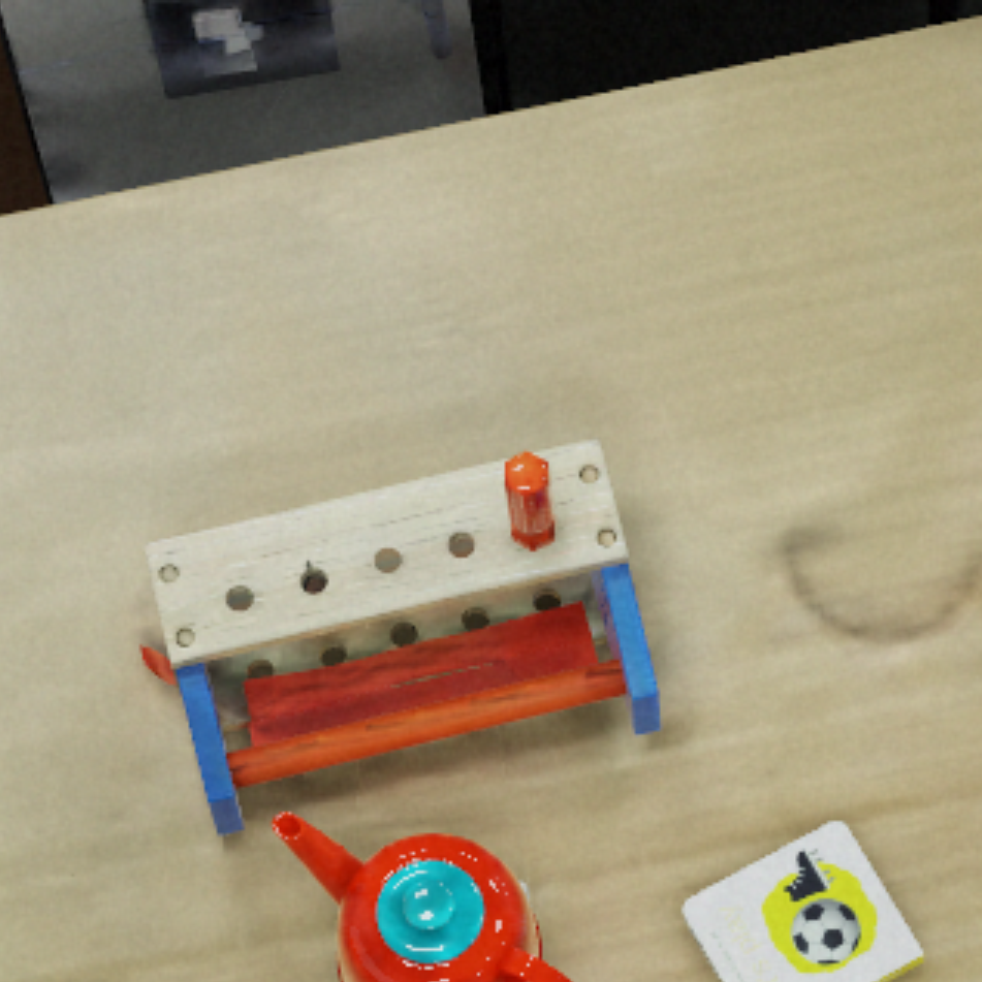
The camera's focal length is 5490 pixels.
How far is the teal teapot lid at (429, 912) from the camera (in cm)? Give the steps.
Physical span ≈ 5.6 cm
Edge pixels: (375, 912), (482, 912)
Span in the image = 482 - 375 = 107 px
Distance = focal length × physical span / span in the image = 5490 × 5.6 / 107 = 287.3 cm
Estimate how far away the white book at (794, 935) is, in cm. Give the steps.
Physical span ≈ 10.1 cm
Edge pixels: (718, 979), (882, 887)
Span in the image = √((882 - 718)² + (979 - 887)²) = 188 px
Distance = focal length × physical span / span in the image = 5490 × 10.1 / 188 = 294.9 cm
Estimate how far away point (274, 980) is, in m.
2.955
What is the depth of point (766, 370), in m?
3.056
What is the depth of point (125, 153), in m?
3.456
